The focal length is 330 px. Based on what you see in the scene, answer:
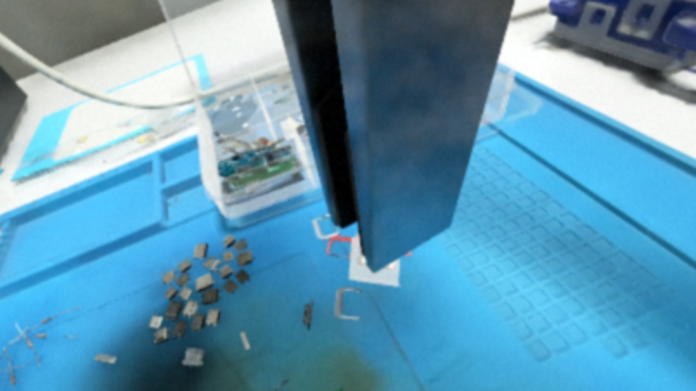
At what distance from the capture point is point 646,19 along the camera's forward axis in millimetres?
243

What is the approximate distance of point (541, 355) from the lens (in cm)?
15.7

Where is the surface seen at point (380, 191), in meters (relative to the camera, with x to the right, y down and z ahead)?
(0.004, -0.002, 0.075)

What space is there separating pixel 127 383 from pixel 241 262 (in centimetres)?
7.9

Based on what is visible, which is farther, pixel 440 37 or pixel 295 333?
pixel 295 333

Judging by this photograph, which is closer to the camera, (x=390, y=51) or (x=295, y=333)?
(x=390, y=51)

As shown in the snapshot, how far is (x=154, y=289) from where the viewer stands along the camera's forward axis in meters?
0.18

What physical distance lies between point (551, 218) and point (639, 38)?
15.0 centimetres

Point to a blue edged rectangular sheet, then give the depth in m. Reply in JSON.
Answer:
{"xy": [64, 130], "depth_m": 0.296}

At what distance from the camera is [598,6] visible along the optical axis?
0.26m

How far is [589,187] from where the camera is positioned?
0.653 ft

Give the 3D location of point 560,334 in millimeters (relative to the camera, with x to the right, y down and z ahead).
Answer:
(77, 53, 161)

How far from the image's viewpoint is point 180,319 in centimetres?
16.8

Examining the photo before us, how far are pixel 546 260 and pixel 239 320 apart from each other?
148 mm

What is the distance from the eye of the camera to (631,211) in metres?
0.19

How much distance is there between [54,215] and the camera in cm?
22.1

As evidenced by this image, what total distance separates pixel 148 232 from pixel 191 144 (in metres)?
0.09

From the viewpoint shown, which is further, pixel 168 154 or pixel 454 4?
pixel 168 154
